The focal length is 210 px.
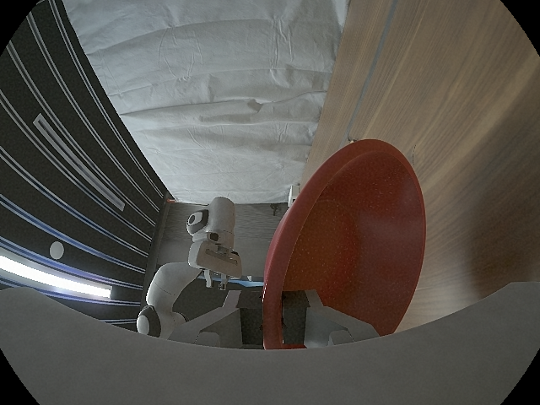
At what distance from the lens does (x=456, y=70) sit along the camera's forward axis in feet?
0.407

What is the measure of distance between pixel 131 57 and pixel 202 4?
0.307 metres

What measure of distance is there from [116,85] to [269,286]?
923 millimetres

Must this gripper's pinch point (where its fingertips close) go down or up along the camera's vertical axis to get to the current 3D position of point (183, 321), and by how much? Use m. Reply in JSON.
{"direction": "down", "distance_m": 0.378}

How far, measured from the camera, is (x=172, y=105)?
70.1 centimetres

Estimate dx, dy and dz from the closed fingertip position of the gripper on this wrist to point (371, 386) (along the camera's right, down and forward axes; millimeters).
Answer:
(15, -15, -65)

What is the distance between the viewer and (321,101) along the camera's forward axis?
2.284 ft

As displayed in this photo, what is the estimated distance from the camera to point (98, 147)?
1.265 metres

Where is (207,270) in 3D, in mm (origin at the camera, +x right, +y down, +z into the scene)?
(-172, 188, 548)

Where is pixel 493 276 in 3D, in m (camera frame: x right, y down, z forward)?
(0.178, 0.059, 0.092)

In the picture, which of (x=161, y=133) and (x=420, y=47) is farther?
(x=161, y=133)

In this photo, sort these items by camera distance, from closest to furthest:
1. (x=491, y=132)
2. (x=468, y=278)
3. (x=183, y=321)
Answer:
(x=491, y=132), (x=468, y=278), (x=183, y=321)

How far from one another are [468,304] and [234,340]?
0.650 feet

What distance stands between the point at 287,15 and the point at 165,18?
356mm

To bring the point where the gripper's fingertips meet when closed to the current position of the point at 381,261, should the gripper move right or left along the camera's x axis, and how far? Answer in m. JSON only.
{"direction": "right", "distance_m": 0.101}

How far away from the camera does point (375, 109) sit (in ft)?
1.047

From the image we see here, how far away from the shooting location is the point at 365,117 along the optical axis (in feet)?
1.179

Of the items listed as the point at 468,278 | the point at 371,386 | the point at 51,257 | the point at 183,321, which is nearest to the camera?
the point at 371,386

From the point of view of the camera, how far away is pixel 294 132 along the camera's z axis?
868 mm

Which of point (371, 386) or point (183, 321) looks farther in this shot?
point (183, 321)

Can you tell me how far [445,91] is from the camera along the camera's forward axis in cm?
14.9

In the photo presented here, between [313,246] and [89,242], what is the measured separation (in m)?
1.844

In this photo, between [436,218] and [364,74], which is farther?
[364,74]

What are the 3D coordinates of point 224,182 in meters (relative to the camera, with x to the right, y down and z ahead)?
(-0.258, -0.113, 1.187)

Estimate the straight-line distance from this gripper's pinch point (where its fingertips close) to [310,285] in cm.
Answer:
7.3

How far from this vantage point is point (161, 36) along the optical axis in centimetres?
44.7

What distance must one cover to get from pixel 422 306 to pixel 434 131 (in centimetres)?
19.8
